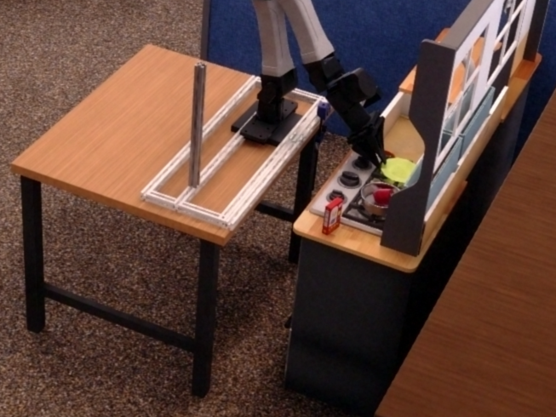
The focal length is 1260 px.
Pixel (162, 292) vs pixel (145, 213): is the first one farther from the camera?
Yes
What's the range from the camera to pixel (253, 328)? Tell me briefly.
Around 10.9ft.
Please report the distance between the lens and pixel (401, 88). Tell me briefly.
Around 11.0ft.
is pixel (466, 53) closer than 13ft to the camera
Yes
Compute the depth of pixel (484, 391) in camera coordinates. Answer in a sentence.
I'd say 7.3ft.
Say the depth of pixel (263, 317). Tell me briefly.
Depth: 11.0ft.
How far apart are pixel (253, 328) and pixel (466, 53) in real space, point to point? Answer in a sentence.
It comes to 3.6ft.
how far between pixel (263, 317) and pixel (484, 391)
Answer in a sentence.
I get 3.9ft.
